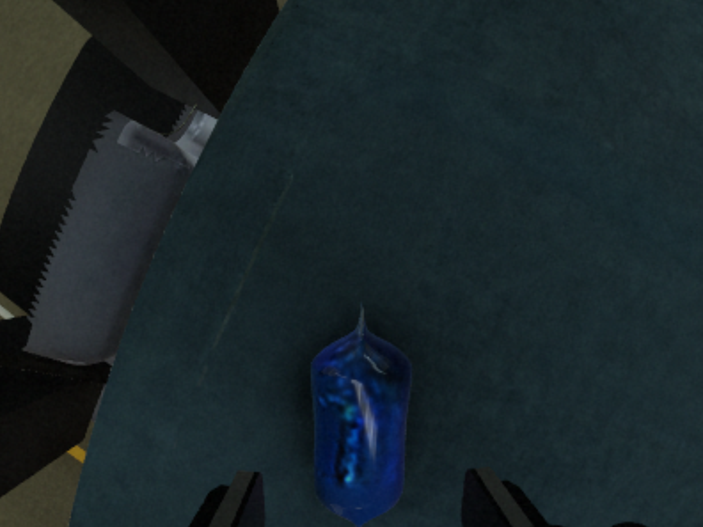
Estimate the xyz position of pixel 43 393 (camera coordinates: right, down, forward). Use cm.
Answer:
(-32.8, 14.1, 37.1)

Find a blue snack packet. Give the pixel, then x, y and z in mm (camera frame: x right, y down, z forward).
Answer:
[347, 369], at (-2, 40, 162)

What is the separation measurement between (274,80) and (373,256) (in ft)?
0.325

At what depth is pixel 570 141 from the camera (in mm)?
202

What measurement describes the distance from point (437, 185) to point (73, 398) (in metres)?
0.493

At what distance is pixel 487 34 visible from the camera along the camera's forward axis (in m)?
0.200

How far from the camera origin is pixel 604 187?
20.2 centimetres

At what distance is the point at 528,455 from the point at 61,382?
47.5 cm

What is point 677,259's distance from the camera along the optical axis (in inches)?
8.02

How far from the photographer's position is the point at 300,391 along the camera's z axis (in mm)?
201

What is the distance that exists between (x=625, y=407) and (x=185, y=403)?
0.238 metres

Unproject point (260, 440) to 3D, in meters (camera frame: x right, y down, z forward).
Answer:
(-0.045, 0.088, 0.201)

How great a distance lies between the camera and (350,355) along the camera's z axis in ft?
0.539

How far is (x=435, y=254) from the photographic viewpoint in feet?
0.661

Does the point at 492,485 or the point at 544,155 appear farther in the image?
the point at 544,155

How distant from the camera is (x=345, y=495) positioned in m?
0.161

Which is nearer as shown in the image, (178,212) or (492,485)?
(492,485)
